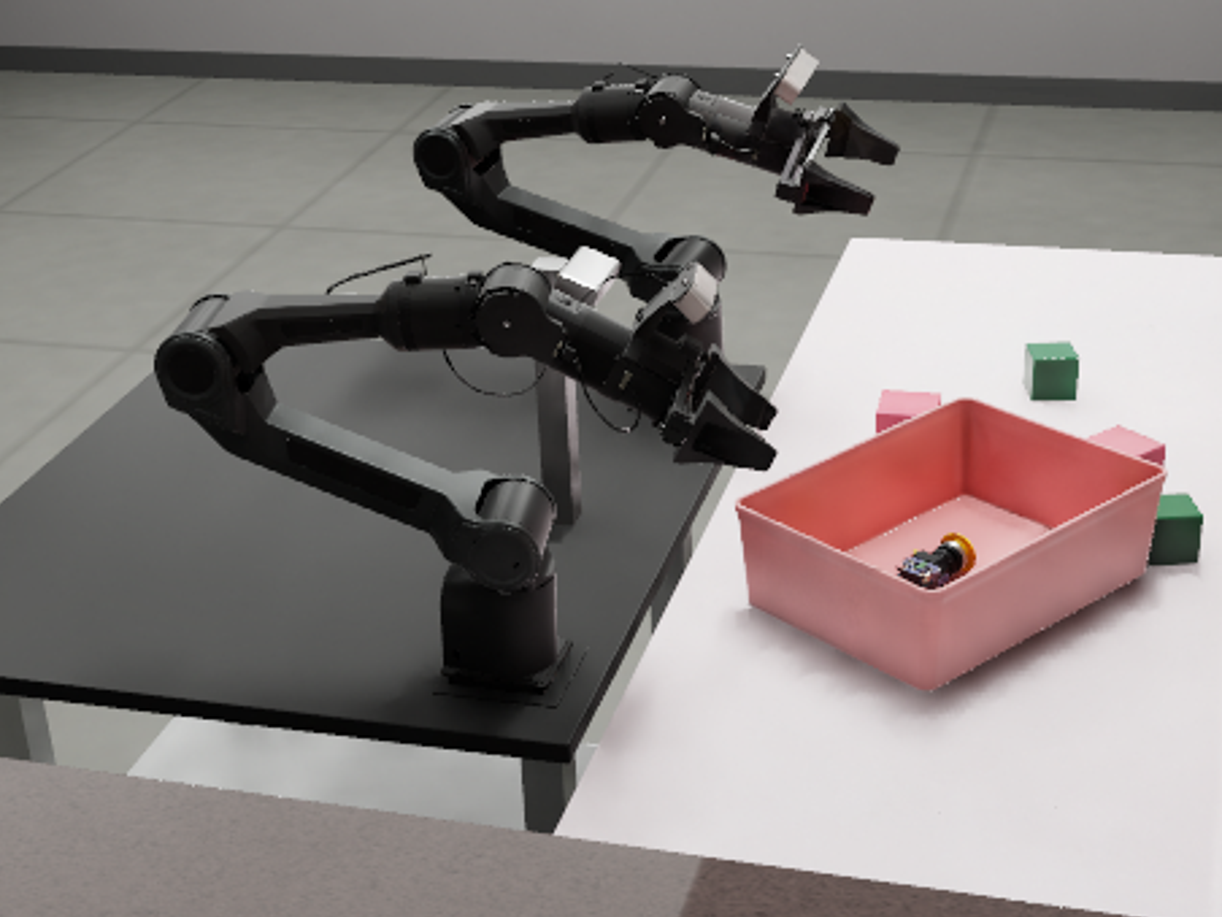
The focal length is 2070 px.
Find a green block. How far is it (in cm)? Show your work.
Location: (1174, 528)
Edge pixels: (1172, 564), (1180, 492)
Size in pixels = √((1180 - 1172)² + (564 - 492)²) = 72 px
Real size ≈ 6.7 cm
Distance = focal length × real size / size in pixels = 2070 × 6.7 / 72 = 192.6 cm
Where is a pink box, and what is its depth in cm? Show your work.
Location: (839, 577)
Edge pixels: (779, 619), (1132, 456)
Size in pixels = √((1132 - 779)² + (619 - 456)²) = 389 px
Real size ≈ 35.5 cm
Distance = focal length × real size / size in pixels = 2070 × 35.5 / 389 = 188.9 cm
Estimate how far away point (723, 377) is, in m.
1.672
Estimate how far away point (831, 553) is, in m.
1.713
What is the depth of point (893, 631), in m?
1.696
